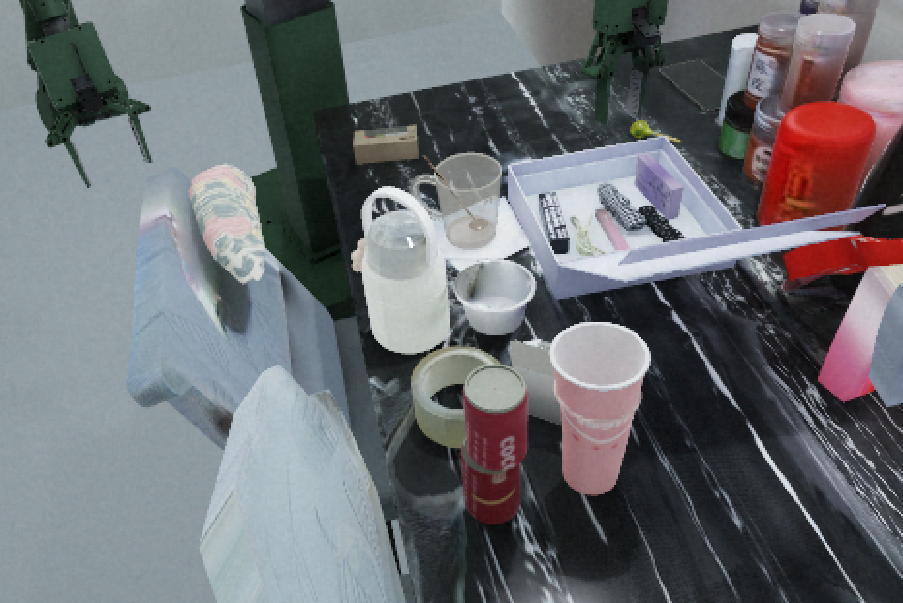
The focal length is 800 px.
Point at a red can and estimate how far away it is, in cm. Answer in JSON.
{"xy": [495, 412], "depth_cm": 64.6}
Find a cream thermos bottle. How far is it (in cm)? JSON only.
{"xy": [392, 313], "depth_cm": 91.0}
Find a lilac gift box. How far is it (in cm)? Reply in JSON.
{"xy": [708, 229], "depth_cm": 102.3}
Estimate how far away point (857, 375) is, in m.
0.783
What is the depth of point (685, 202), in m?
1.076
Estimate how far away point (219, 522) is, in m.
0.554
